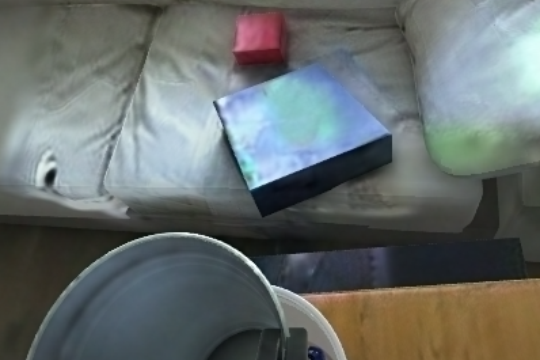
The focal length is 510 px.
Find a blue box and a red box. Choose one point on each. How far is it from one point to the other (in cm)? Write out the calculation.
Blue box: pixel (307, 127), depth ≈ 106.6 cm
Red box: pixel (269, 41), depth ≈ 124.9 cm
Gap across the image ≈ 23.8 cm
Depth gap = 124.9 - 106.6 = 18.3 cm
Distance = √(gap across the image² + depth gap²) = √(23.8² + 18.3²) = 30.0 cm
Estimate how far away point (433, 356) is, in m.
0.394
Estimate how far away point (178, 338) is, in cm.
25.5
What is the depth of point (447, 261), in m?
0.949
